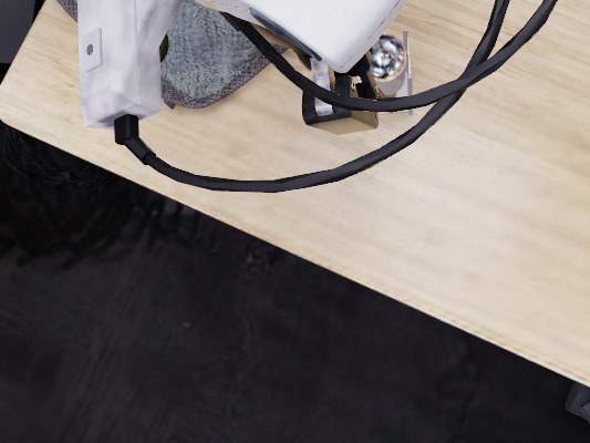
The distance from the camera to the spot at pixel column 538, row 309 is 0.47m.
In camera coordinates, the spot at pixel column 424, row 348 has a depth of 1.19m.
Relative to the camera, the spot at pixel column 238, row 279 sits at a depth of 1.27m.
